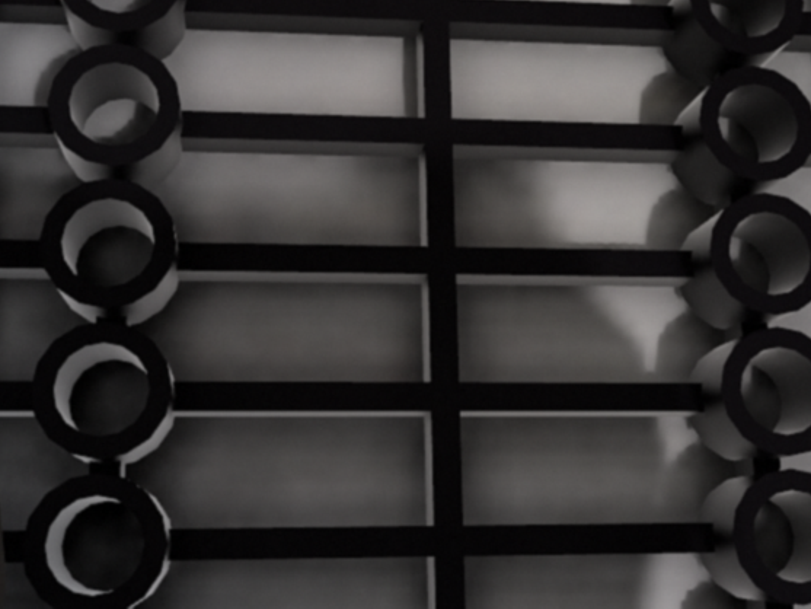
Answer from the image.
Give the vertical distance between the gripper's pointing direction and the surface at (768,66) in the hand-mounted camera view.
Answer: 1.2 inches up
How far laterally do the gripper fingers have to travel to be aligned with the surface at (768,66)?
Answer: 1.7 inches right
Compute the left/right, up/down and forward/back components of the move to the surface at (95,242), in the hand frame.
Answer: 1.4 inches left, then 0.6 inches up, then 1.4 inches forward
After a 4 inches push forward along its pointing axis, is the end effector still shy of the surface at (768,66)? Answer yes or no.
Answer: No
